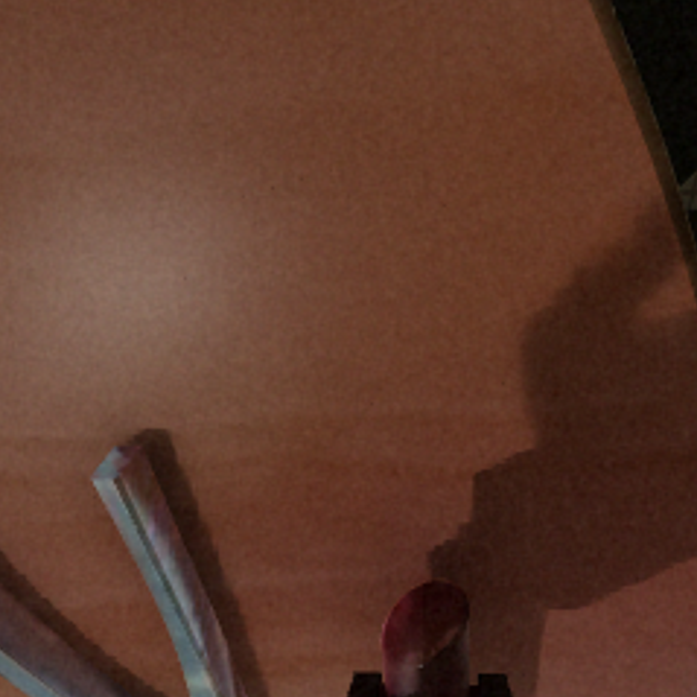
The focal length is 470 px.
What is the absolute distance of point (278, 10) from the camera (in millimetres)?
49

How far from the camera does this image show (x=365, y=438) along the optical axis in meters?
0.077

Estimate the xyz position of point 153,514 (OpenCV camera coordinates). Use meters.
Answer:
(-0.030, 0.027, 0.087)

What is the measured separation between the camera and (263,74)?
0.053m

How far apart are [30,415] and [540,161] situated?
0.084 meters

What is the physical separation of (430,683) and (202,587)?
0.058 m

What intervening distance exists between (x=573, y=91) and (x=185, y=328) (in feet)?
0.188

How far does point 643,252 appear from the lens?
0.054m

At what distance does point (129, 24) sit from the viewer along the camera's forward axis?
0.173 ft

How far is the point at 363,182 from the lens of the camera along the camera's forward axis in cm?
5.6

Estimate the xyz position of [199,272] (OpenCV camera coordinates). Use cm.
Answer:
(-1.7, -1.0, 6.6)

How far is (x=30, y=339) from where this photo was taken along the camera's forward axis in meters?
0.076

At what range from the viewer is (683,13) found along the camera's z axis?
0.317 metres

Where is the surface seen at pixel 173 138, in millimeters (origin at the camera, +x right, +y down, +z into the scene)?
(-18, -24, 58)

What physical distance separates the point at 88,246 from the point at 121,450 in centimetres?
3.3

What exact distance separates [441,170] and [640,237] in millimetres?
26

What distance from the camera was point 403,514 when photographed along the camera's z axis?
86 mm
